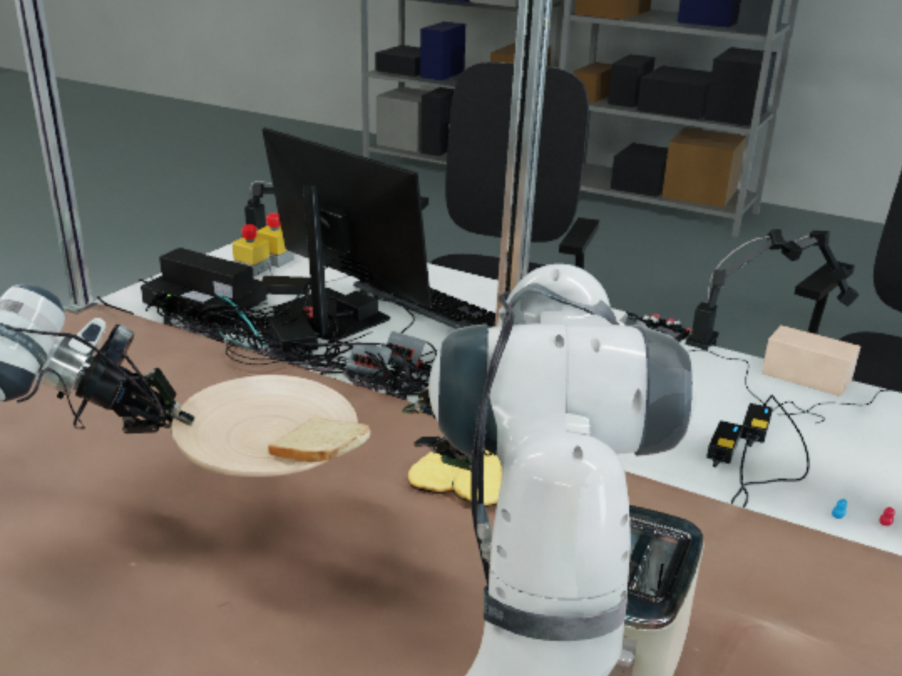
| true width of the light tan block (feet) | 0.4 |
| the light tan block end-to-end length (feet) | 0.6 |
